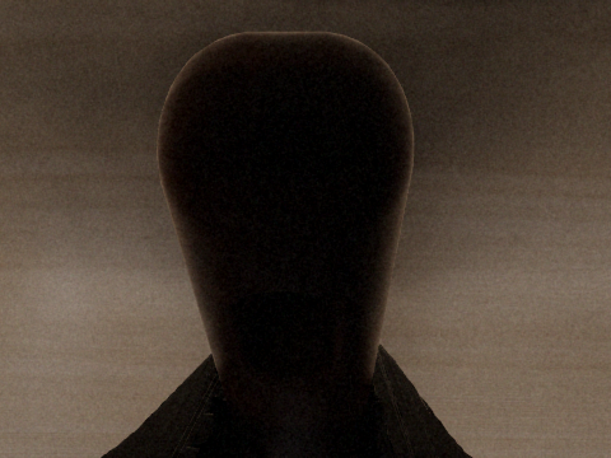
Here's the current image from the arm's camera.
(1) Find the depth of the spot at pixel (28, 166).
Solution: 8.4 centimetres.
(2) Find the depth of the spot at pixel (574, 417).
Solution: 15.5 centimetres.
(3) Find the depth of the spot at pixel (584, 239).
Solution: 9.6 centimetres.
